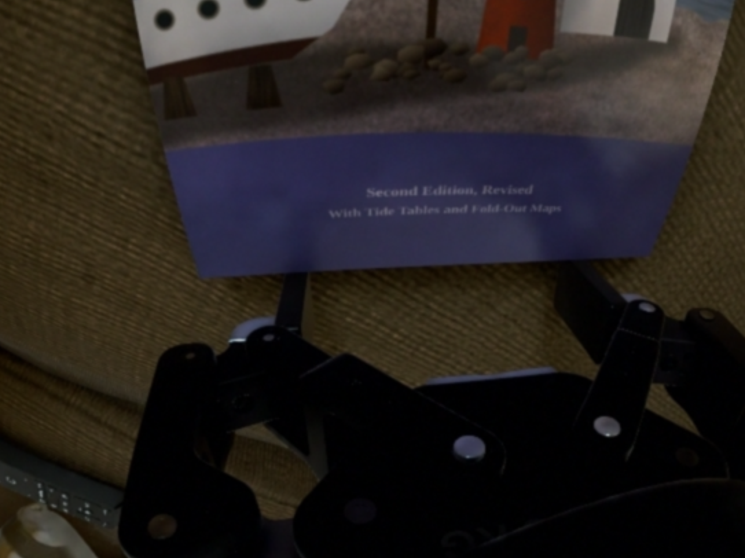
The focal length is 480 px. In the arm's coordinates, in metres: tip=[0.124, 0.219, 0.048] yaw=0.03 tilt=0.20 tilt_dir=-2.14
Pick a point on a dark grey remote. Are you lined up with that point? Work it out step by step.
Dark grey remote: pixel (13, 474)
Spot straight below the gripper: (422, 187)
Error right in the image ≈ -0.258 m
Error up in the image ≈ -0.133 m
Image right, in the arm's axes = (cos(yaw), sin(yaw)) = (cos(0.03), sin(0.03)) = (1.000, 0.030)
Image up, in the arm's axes = (-sin(yaw), cos(yaw)) = (-0.030, 1.000)
Move = error right × image right + error up × image up = -0.258 × (1.000, 0.030) + (-0.133) × (-0.030, 1.000) = (-0.254, -0.141) m
New position = tip + move = (0.124, 0.219) + (-0.254, -0.141) = (-0.130, 0.078) m
Length of the move = √((-0.254)² + (-0.141)²) = 0.291 m
Lined up (within 0.02 m)? 0.291 ≥ 0.02, so no
